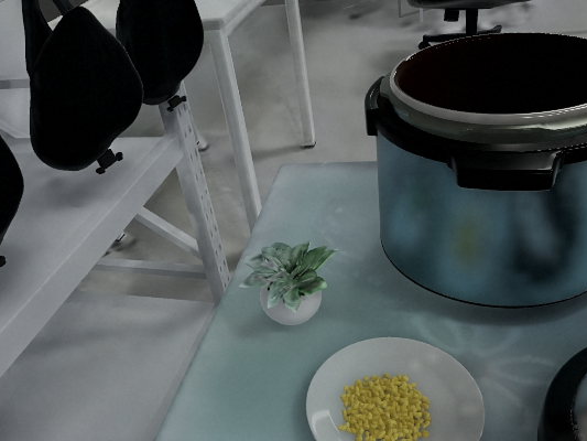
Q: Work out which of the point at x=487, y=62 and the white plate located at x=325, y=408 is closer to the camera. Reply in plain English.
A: The white plate located at x=325, y=408 is closer to the camera.
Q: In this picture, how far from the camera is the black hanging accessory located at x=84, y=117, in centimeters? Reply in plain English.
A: The black hanging accessory located at x=84, y=117 sits about 71.2 cm away.
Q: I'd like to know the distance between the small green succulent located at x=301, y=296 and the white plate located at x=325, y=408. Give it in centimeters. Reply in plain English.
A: Somewhere around 12.4 cm.
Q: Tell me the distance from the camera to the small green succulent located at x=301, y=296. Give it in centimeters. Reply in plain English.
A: Somewhere near 58.9 cm.
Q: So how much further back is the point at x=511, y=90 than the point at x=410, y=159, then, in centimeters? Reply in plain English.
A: 13.6 cm farther.
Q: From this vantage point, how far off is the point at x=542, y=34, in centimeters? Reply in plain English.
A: I'd say 61.3 cm.
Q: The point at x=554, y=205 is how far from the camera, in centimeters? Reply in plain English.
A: About 48.9 cm.
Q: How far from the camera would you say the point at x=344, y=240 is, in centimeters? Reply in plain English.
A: About 72.8 cm.
